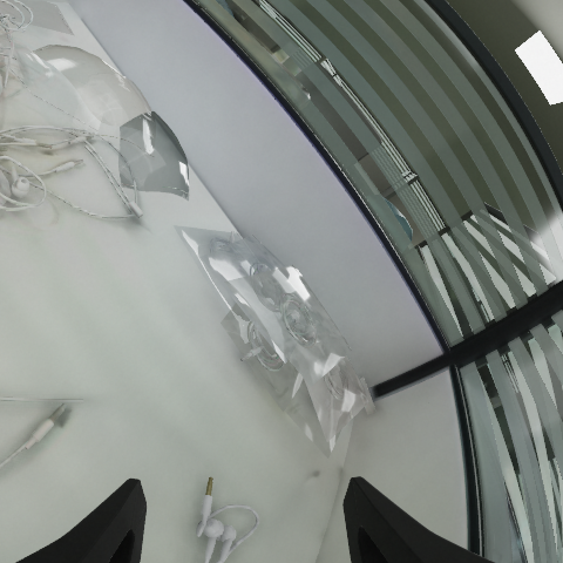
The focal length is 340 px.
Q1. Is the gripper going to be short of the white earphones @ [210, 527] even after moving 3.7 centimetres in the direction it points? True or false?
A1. True.

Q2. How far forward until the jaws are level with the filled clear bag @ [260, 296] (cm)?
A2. 17.8 centimetres along the approach axis.

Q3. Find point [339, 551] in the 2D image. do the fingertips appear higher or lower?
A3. In the 2D image, the fingertips appear higher than point [339, 551].

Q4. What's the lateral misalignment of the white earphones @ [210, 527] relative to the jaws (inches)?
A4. 0.7 inches left or so.

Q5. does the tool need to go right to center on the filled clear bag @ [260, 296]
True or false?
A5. True.

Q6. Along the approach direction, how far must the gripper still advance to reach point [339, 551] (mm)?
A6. Looks like 74 millimetres.

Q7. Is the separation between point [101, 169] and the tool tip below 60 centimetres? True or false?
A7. True.

